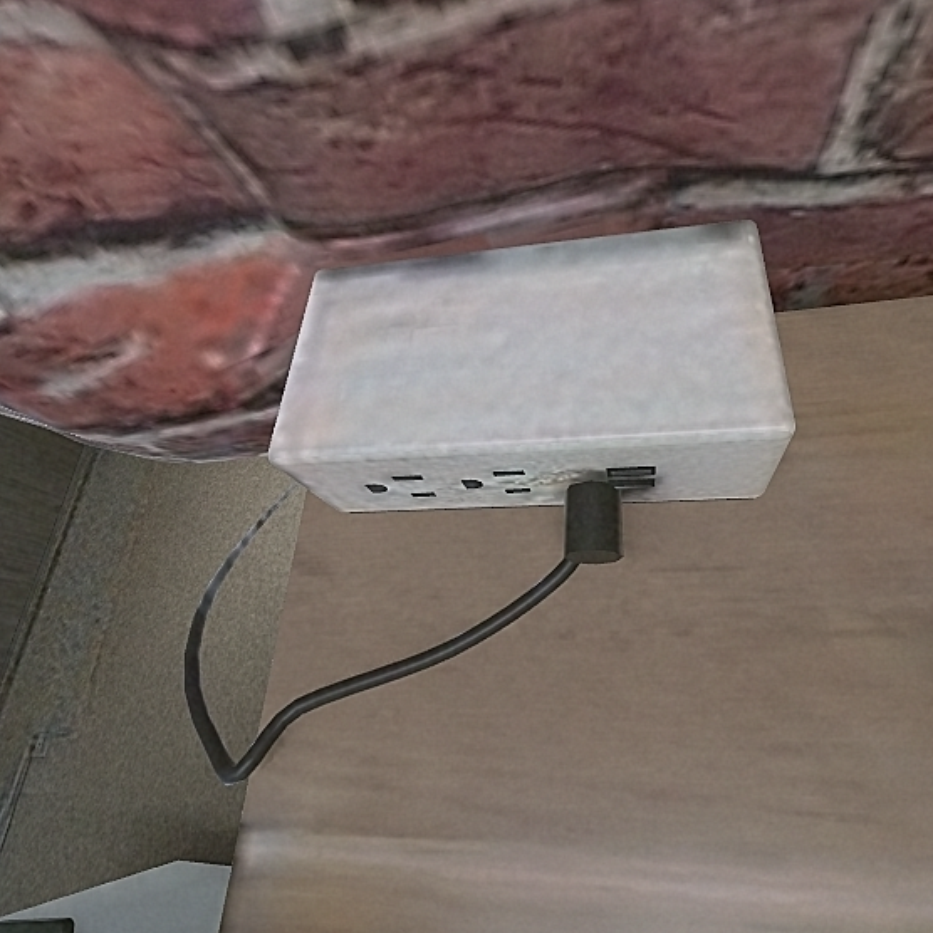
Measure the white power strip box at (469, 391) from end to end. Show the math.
Real size ≈ 13.7 cm
Opposite edges: (278, 414), (781, 355)
Size in pixels = √((781 − 278)² + (414 − 355)²) = 506 px
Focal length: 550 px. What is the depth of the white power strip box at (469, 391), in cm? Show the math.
Depth = focal length × real size ÷ size in pixels = 550 × 13.7 ÷ 506 = 14.9 cm
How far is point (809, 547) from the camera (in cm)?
16.4
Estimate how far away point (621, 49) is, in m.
0.14
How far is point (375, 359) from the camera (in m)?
0.16
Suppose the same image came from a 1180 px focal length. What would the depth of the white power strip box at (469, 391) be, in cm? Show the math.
Depth = focal length × real size ÷ size in pixels = 1180 × 13.7 ÷ 506 = 31.9 cm
